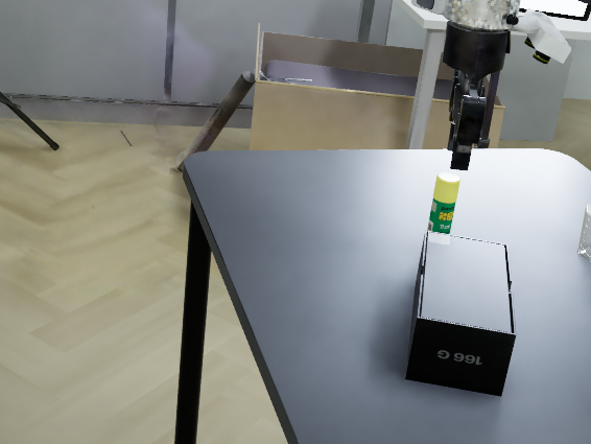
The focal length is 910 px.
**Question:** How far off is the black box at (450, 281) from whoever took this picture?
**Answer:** 0.98m

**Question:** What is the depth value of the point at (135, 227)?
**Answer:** 2.75m

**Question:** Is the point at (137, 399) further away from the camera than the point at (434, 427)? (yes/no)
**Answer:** yes

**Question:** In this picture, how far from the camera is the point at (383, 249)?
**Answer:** 1.20m

